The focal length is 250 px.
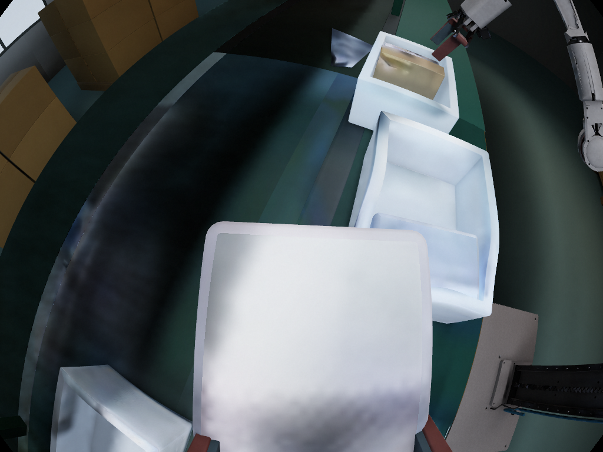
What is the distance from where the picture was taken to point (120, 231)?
0.37m

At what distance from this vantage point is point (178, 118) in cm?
47.9

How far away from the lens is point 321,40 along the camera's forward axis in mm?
622

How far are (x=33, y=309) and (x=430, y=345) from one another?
2.193ft

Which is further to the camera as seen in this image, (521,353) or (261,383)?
(521,353)

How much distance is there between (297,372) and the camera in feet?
0.23

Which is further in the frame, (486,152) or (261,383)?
(486,152)

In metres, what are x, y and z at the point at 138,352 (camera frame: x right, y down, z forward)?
(-0.250, 0.195, 0.298)

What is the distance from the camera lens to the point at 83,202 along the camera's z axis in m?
0.40

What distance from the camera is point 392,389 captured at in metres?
0.07

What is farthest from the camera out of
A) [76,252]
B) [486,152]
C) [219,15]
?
[219,15]

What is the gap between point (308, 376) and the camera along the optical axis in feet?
0.23

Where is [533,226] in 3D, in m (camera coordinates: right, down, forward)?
(1.617, 0.002, 1.234)

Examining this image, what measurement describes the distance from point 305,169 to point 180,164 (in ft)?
0.77

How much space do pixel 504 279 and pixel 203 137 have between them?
1573 millimetres

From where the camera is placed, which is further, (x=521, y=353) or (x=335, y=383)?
(x=521, y=353)

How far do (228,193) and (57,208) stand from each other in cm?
44.3

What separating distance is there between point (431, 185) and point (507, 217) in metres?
1.39

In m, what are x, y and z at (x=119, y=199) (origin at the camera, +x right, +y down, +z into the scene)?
(-0.350, -0.052, 0.399)

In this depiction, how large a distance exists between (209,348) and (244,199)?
1.127 ft

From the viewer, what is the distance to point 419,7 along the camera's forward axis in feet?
2.90

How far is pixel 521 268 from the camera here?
112.0 centimetres

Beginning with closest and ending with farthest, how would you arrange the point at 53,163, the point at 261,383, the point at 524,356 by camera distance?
the point at 261,383
the point at 53,163
the point at 524,356
